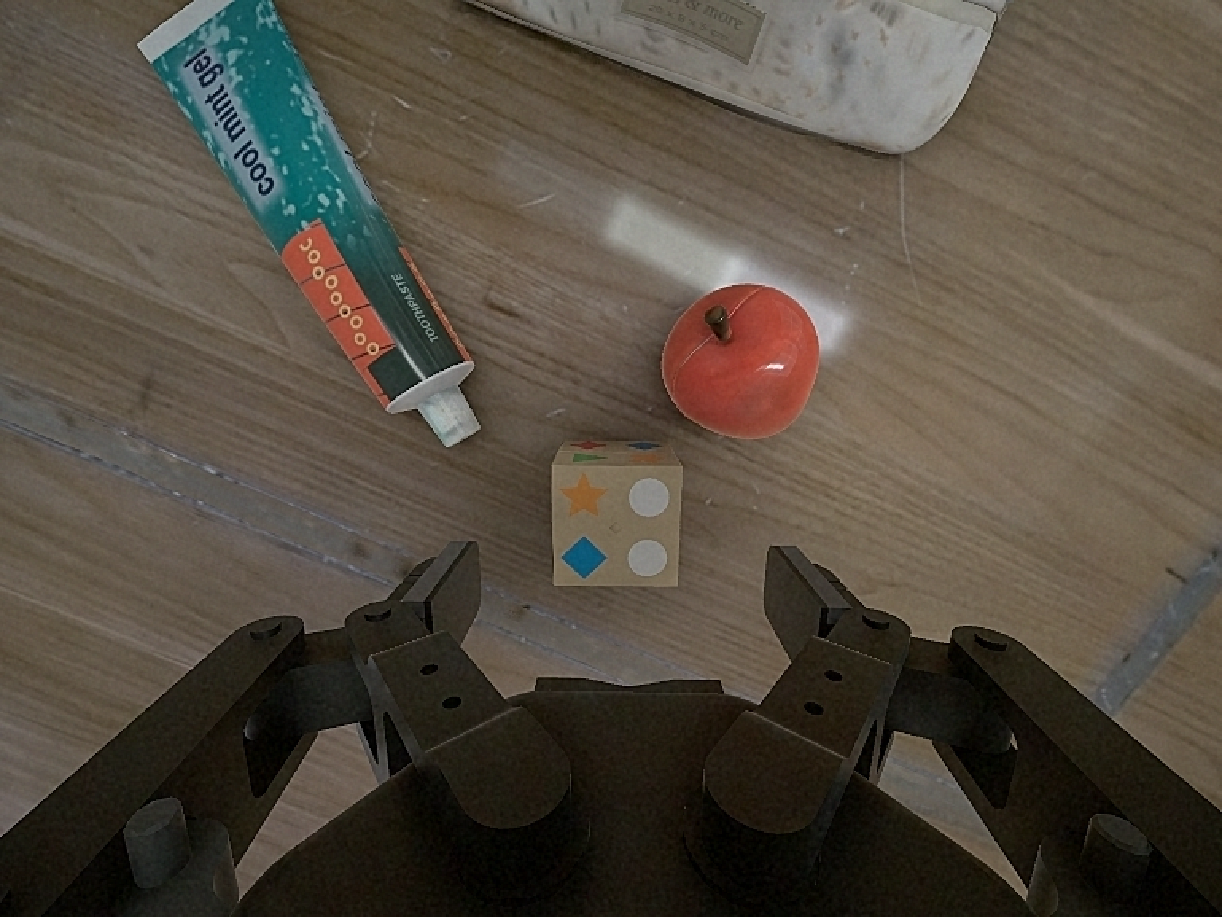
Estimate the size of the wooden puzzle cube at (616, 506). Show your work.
Real span ≈ 6.2 cm
Edge pixels: (616, 441), (616, 585)
Span in the image = 585 − 441 = 144 px
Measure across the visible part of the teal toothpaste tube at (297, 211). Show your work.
Real span ≈ 4.3 cm
Edge pixels: (264, 234), (360, 169)
Span in the image = √((360 − 264)² + (234 − 169)²) = 116 px
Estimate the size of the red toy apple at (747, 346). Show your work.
Real span ≈ 5.4 cm
Edge pixels: (707, 427), (776, 289)
Span in the image = √((776 − 707)² + (427 − 289)²) = 154 px
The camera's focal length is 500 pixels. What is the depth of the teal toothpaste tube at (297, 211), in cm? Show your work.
Distance = focal length × real span ÷ span in the image = 500 × 4.3 ÷ 116 = 18.5 cm
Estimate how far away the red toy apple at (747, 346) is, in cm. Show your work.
Distance = focal length × real span ÷ span in the image = 500 × 5.4 ÷ 154 = 17.5 cm
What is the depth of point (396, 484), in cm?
23.4
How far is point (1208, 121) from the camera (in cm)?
19.9
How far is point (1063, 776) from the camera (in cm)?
6.7
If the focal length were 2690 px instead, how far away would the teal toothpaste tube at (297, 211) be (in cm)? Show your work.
Distance = focal length × real span ÷ span in the image = 2690 × 4.3 ÷ 116 = 99.7 cm
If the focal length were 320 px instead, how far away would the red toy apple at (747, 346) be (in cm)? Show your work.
Distance = focal length × real span ÷ span in the image = 320 × 5.4 ÷ 154 = 11.2 cm
